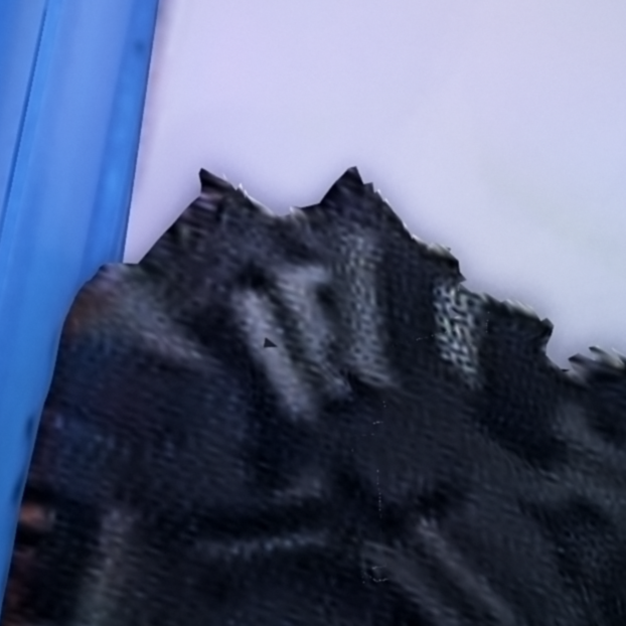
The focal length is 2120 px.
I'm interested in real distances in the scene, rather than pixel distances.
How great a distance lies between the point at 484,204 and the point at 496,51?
2.4 centimetres

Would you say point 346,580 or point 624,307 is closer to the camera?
point 346,580

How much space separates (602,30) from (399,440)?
7.3 cm

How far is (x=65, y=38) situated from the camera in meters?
0.295

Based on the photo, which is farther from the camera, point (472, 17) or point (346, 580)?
point (472, 17)

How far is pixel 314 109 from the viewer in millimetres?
323

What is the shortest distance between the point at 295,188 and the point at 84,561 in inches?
2.56

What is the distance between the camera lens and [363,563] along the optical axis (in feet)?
0.969

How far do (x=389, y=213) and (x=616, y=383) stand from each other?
0.138ft

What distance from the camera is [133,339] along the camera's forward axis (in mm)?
311

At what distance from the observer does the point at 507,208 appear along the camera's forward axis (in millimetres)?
322

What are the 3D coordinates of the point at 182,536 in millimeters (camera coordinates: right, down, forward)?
(-18, 32, 299)

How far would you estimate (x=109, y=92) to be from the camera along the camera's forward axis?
0.316 metres

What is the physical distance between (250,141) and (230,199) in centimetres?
1.2

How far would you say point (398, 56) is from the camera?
32.5 centimetres

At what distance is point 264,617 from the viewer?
0.293m

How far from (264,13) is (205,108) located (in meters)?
0.017

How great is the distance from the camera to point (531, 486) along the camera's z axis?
302 millimetres

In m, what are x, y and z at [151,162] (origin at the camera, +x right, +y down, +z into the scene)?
(-0.024, -0.023, 0.321)

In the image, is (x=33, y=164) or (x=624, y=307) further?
(x=624, y=307)

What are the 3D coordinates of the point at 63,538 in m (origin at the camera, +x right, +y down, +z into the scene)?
(-0.036, 0.032, 0.302)
